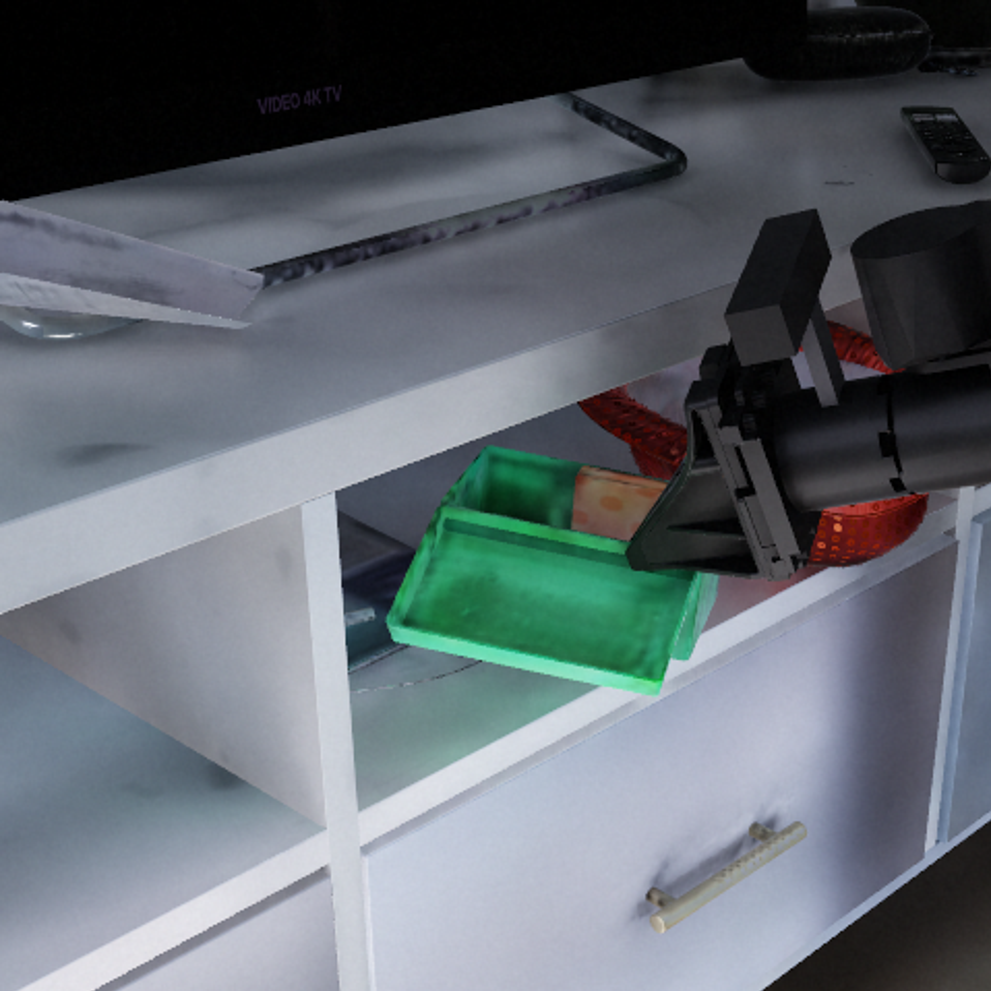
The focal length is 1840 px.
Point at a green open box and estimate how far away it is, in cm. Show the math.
Pixel: (530, 594)
Opposite edges: (423, 538), (715, 600)
Span in the image = sqrt((715 - 423)**2 + (600 - 538)**2) = 299 px
Physical span ~ 15.7 cm
Distance from the camera = focal length * physical span / span in the image = 1840 * 15.7 / 299 = 96.6 cm
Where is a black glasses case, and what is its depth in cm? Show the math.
Pixel: (863, 40)
Opposite edges: (858, 6), (861, 80)
Span in the image = sqrt((861 - 858)**2 + (80 - 6)**2) = 74 px
Physical span ~ 5.5 cm
Distance from the camera = focal length * physical span / span in the image = 1840 * 5.5 / 74 = 136.8 cm
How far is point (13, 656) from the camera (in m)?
1.009
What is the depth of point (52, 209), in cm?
105.5
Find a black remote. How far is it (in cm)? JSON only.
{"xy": [944, 139], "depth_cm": 119.0}
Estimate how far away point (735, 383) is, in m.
0.844
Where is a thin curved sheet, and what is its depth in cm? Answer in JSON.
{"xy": [42, 265], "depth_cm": 88.1}
